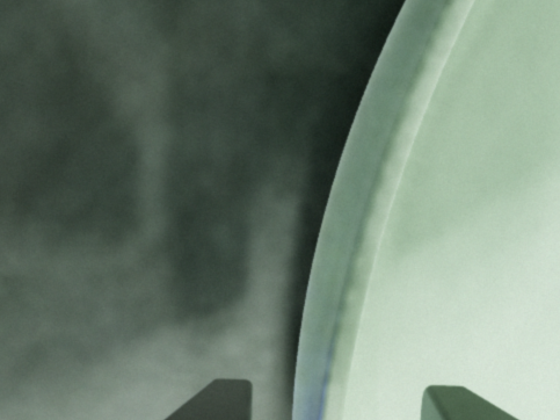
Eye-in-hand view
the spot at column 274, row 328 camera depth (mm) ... 135
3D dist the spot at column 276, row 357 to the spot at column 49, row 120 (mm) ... 47
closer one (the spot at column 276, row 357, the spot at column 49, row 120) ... spot at column 49, row 120
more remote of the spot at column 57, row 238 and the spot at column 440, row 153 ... spot at column 440, row 153
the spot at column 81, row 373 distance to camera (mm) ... 119
